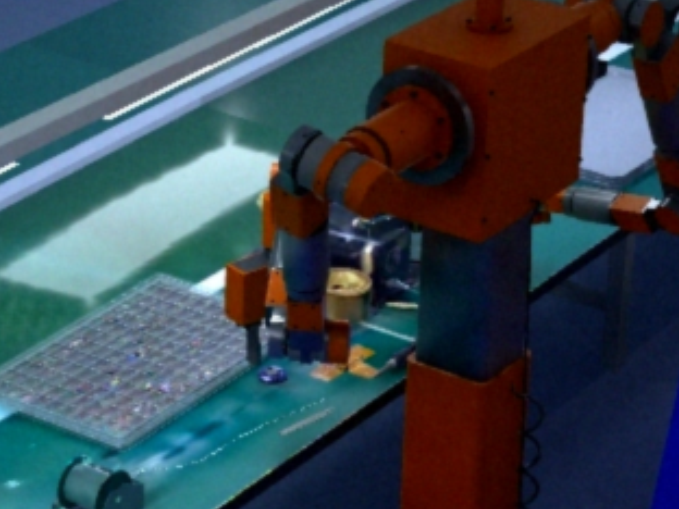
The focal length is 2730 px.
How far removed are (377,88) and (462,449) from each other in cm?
59.4

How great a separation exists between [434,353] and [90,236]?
95.1 cm

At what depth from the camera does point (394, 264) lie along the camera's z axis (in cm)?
446.2

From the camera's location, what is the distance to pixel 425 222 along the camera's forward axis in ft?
12.414

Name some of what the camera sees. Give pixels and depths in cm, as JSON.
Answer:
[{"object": "clear plastic tray", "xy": [70, 407], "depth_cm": 407.5}]

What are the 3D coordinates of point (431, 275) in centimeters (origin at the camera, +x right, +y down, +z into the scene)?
(13.2, 3.0, 390.5)

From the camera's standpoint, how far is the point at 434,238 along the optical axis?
387.9cm

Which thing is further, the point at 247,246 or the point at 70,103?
the point at 247,246

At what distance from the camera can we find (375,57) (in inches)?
215.79

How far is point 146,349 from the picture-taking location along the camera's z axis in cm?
424.3

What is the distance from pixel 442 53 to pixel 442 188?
0.193 m

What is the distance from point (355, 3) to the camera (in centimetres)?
570.5

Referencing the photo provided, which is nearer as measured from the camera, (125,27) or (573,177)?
(573,177)

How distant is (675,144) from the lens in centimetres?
419.1

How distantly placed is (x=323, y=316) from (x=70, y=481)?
0.421 metres

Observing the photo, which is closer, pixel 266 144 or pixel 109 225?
pixel 109 225

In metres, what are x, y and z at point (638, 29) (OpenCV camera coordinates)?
(0.442, -0.333, 4.022)

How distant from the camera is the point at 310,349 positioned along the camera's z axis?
3.823m
